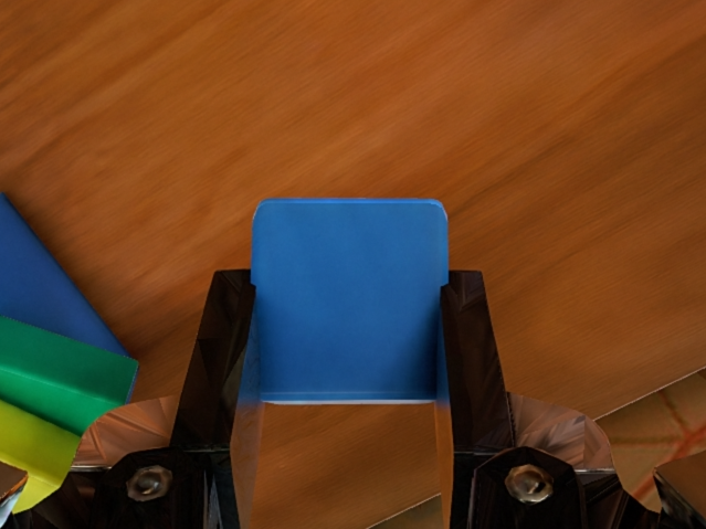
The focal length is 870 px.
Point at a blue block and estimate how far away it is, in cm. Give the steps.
Location: (366, 308)
Edges: (349, 199), (349, 404)
Size in pixels = 404 - 199 = 205 px
Actual size: about 2.9 cm
Distance = focal length * actual size / size in pixels = 870 * 2.9 / 205 = 12.3 cm
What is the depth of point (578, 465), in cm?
10.1
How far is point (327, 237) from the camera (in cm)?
12.7
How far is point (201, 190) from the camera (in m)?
0.205
